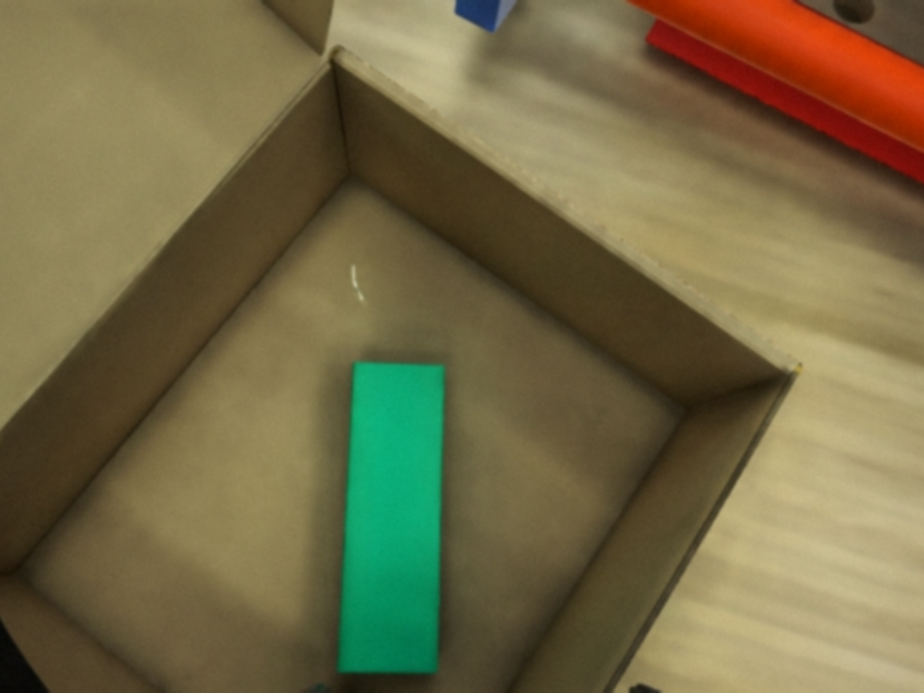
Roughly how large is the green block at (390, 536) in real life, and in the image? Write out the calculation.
Real size ≈ 8.9 cm
Endpoints: (387, 673), (395, 364)
Size in pixels = √((395 - 387)² + (673 - 364)²) = 309 px
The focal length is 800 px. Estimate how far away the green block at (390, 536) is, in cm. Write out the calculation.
Depth = focal length · real size / size in pixels = 800 · 8.9 / 309 = 23.0 cm
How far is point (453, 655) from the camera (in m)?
0.244
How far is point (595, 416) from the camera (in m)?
0.265
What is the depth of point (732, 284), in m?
0.283
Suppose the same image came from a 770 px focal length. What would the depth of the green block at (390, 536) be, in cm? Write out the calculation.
Depth = focal length · real size / size in pixels = 770 · 8.9 / 309 = 22.2 cm
